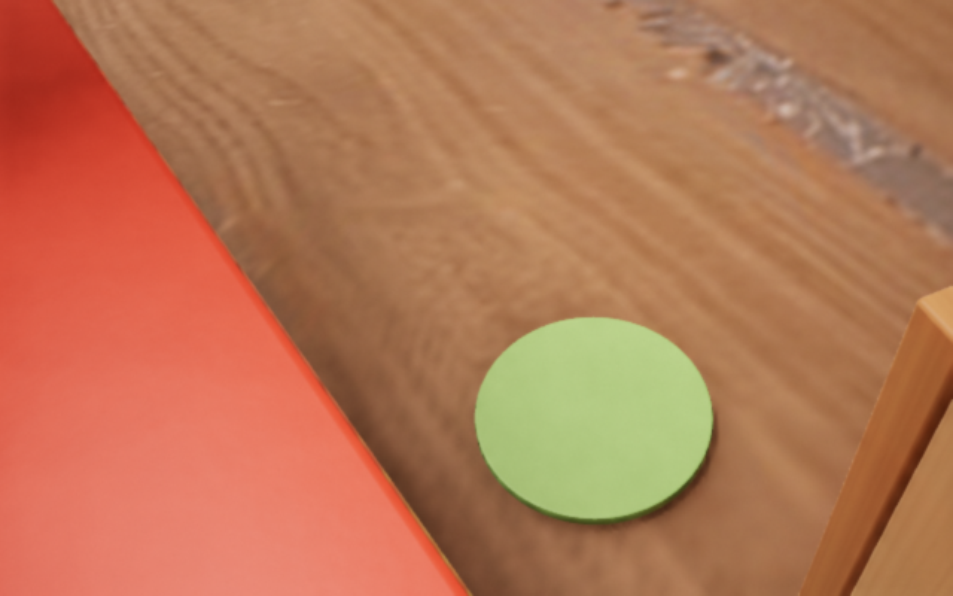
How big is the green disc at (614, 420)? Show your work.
Real size ≈ 4.3 cm
Edges: (475, 420), (713, 420)
Size in pixels = 713 − 475 = 238 px
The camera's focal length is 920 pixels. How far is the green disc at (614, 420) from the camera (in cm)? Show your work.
Depth = focal length × real size / size in pixels = 920 × 4.3 / 238 = 16.6 cm
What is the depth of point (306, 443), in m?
0.081
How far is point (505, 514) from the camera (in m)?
0.163
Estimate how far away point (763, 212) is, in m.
0.201
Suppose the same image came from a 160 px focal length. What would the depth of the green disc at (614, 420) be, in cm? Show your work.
Depth = focal length × real size / size in pixels = 160 × 4.3 / 238 = 2.9 cm
